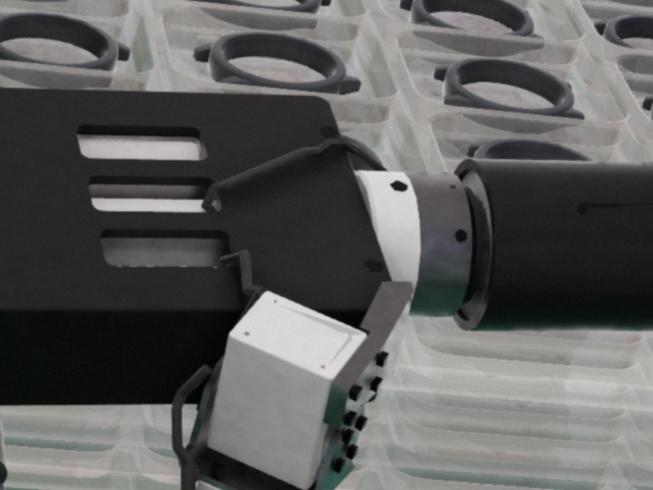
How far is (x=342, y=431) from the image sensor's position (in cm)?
69.8

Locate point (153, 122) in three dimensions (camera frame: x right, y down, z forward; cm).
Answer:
(-5.0, -3.5, 77.8)

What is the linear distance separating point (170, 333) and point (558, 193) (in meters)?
0.127

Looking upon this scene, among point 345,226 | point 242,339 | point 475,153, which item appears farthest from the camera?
point 475,153

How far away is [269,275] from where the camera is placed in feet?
2.398

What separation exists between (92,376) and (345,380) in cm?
7.6

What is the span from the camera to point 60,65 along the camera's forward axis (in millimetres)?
961

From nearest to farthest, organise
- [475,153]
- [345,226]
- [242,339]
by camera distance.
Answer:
1. [242,339]
2. [345,226]
3. [475,153]

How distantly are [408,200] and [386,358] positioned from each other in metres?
0.077

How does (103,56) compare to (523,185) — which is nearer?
(523,185)

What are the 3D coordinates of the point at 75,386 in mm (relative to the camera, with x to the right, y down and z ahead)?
(-67, 38, 722)

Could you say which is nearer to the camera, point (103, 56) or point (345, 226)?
point (345, 226)

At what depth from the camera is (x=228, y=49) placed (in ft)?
3.325

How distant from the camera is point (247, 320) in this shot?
69.7 centimetres

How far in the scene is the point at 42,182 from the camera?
2.449 ft

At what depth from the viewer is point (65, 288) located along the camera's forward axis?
2.333 feet

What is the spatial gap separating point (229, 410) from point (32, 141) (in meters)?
0.108

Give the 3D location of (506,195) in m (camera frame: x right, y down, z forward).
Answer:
(0.051, -0.014, 0.768)

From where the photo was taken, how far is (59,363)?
28.17 inches

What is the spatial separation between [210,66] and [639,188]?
26.1 cm

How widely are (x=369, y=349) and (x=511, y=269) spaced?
0.267ft

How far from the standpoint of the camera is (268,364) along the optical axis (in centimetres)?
69.0
